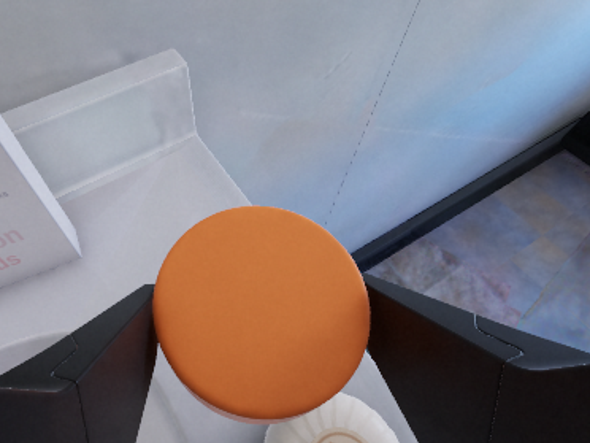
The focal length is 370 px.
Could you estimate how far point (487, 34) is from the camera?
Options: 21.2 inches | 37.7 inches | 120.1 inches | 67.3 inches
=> 21.2 inches
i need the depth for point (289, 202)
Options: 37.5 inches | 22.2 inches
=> 22.2 inches
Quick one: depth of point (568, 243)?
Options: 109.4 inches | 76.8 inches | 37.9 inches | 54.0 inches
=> 54.0 inches
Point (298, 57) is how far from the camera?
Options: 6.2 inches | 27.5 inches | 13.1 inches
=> 13.1 inches
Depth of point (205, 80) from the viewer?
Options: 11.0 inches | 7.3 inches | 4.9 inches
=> 11.0 inches
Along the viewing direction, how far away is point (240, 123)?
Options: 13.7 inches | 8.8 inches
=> 13.7 inches
